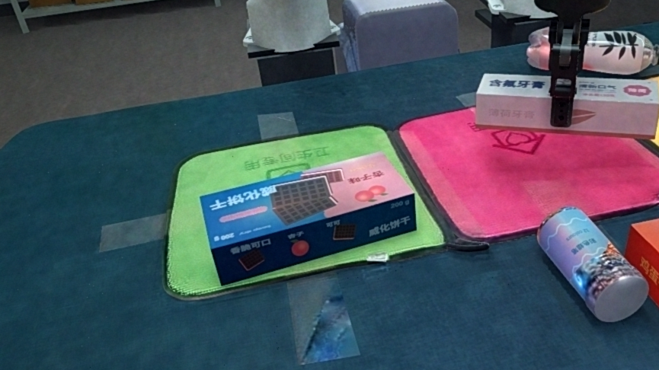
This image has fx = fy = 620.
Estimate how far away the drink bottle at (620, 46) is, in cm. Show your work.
Actual span ≈ 6.4 cm
Edge pixels: (620, 31), (620, 73)
Apparent span = 73 - 31 = 42 px
Depth = focal length * actual span / apparent span = 620 * 6.4 / 42 = 94.5 cm
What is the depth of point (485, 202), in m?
0.70
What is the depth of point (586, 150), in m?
0.78
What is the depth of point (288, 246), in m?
0.61
